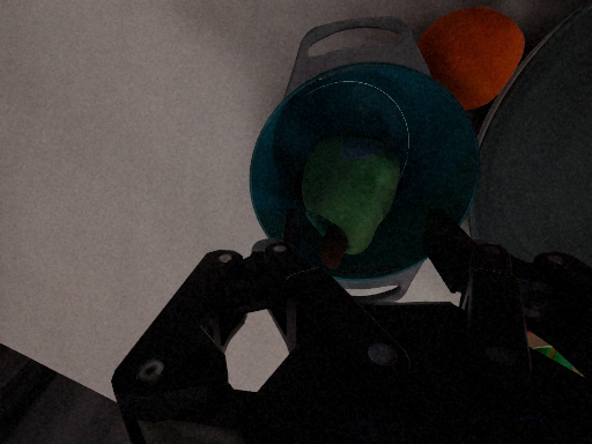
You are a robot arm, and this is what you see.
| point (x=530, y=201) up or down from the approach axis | down |
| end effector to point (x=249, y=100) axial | 90 mm |
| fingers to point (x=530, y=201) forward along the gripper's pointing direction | 81 mm |
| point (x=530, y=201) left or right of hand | right |
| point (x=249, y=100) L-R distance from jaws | left: 65 mm |
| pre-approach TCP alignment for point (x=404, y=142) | right: 41 mm, up: 20 mm |
